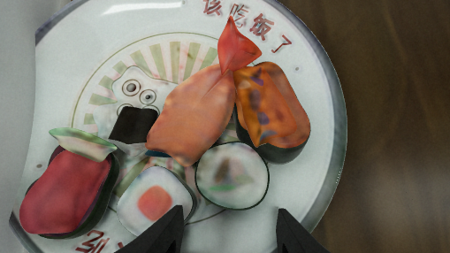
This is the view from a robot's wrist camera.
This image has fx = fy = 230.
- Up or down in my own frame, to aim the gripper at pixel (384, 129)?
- The gripper should go up.
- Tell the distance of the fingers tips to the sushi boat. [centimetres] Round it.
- 5 centimetres in a straight line.
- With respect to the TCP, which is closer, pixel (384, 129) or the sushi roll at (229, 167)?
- The answer is the sushi roll at (229, 167).
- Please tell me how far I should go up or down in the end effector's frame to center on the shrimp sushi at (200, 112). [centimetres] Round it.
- You'd move 4 centimetres up.
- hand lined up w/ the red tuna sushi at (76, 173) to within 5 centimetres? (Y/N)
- N.
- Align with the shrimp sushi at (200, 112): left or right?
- Pretty sure it's left.
